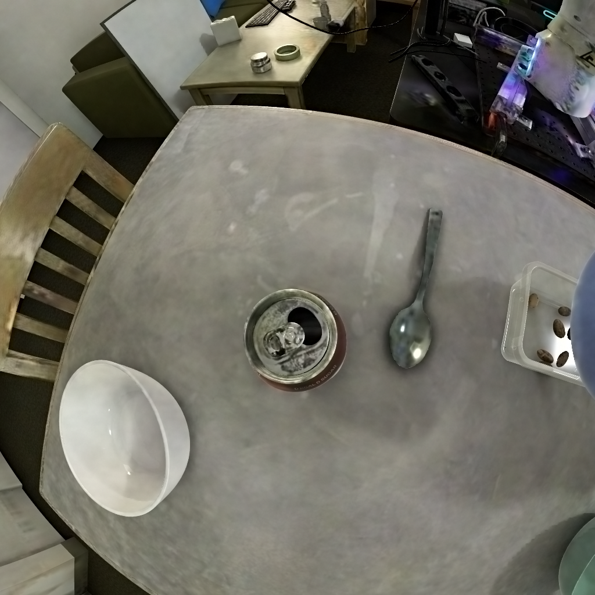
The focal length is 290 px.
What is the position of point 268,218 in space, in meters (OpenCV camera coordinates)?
(-0.034, -0.091, 0.325)

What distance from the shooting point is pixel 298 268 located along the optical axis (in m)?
0.303

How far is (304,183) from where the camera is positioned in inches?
13.02

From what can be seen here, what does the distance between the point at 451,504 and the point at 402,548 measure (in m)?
0.070

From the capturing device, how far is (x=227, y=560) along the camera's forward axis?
0.228 m

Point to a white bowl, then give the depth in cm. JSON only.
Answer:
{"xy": [111, 448], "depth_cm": 26.3}

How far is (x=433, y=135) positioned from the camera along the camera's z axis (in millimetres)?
357

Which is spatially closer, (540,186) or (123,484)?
(123,484)

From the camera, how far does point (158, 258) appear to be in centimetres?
33.7

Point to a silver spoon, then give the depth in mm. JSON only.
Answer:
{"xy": [412, 321], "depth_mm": 267}

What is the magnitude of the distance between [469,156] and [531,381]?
28.8 cm

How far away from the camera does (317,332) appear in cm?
27.8

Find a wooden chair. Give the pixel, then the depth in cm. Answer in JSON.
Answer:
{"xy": [27, 219], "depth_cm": 31.2}

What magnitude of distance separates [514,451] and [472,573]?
16.0cm

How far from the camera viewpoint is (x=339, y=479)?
0.241m

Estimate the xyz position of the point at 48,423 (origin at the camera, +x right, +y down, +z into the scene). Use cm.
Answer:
(-39.1, 19.8, 30.6)

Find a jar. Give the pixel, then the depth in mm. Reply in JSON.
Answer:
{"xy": [261, 67], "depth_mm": 854}

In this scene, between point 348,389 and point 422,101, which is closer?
point 348,389

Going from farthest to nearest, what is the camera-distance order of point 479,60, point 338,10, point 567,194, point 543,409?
point 338,10, point 479,60, point 567,194, point 543,409

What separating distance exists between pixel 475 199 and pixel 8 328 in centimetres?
70.8

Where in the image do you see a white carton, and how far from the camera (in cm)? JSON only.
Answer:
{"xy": [222, 29], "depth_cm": 94.2}

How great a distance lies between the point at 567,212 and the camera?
265 mm
